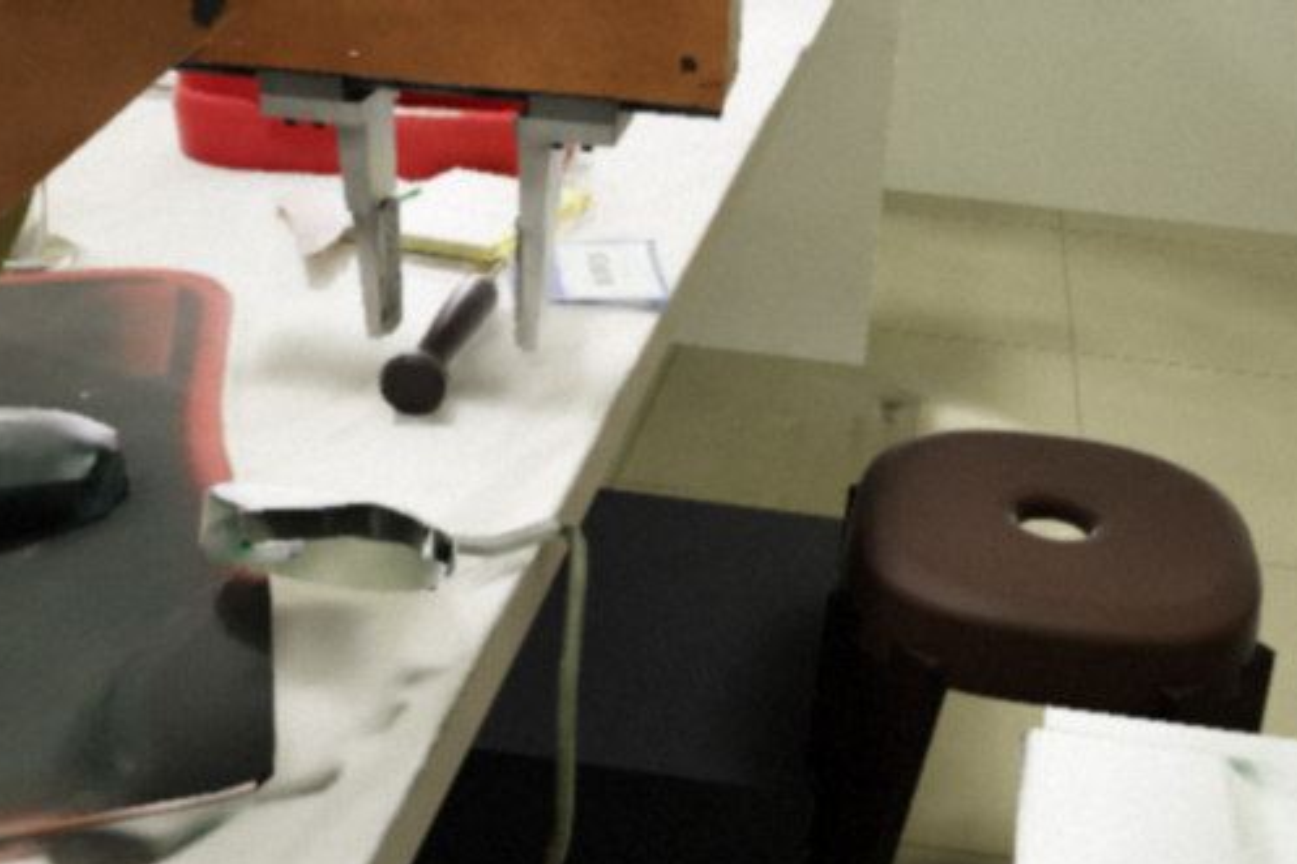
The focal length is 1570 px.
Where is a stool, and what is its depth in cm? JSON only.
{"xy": [914, 619], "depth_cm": 97.9}
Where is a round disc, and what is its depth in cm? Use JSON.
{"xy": [272, 512], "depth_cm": 31.7}
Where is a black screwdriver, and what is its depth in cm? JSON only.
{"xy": [442, 343], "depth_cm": 45.6}
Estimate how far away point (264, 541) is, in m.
0.32
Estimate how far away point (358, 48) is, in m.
0.41
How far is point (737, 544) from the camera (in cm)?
133.4
